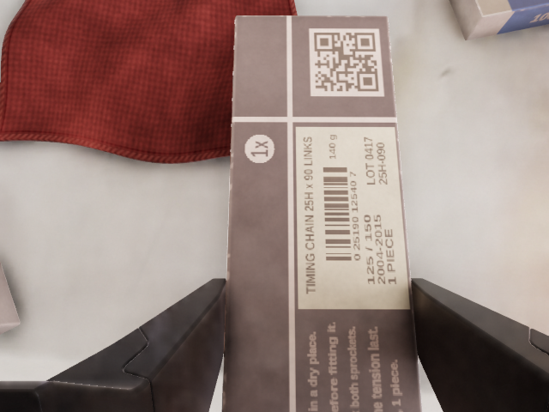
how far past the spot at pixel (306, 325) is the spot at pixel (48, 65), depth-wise Looks like 65 mm.
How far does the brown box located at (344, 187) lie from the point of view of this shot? Depth: 110 mm.
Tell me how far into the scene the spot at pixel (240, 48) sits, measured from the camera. 122 mm, roughly.
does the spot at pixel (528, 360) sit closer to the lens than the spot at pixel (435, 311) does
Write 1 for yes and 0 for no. 1
